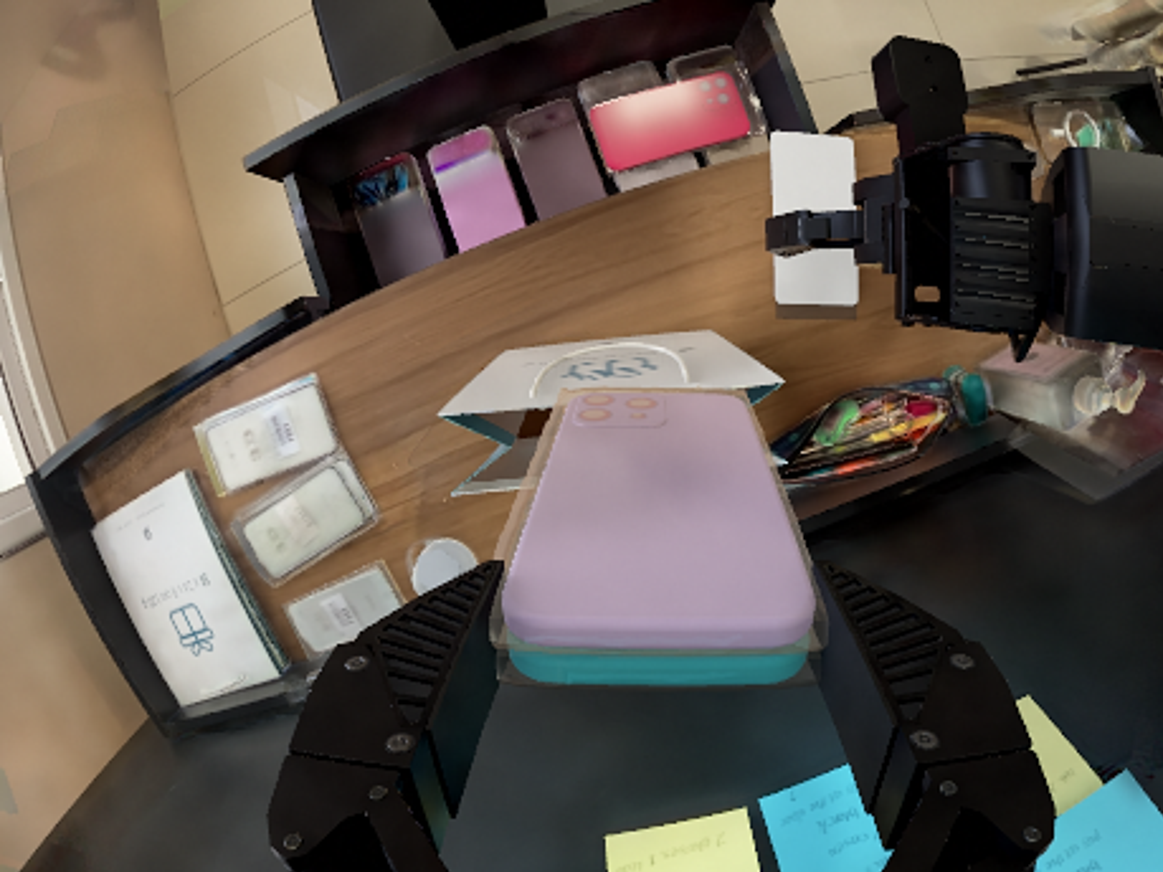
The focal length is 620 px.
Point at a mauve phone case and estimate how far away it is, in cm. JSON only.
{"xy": [551, 188], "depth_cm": 61.0}
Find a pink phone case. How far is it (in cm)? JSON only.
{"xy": [632, 112], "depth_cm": 58.1}
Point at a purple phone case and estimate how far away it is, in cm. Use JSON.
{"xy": [690, 569], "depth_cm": 16.0}
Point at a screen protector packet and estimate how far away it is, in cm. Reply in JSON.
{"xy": [300, 528], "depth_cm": 55.8}
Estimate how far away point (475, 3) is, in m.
0.63
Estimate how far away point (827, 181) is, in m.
0.51
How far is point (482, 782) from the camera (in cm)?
38.2
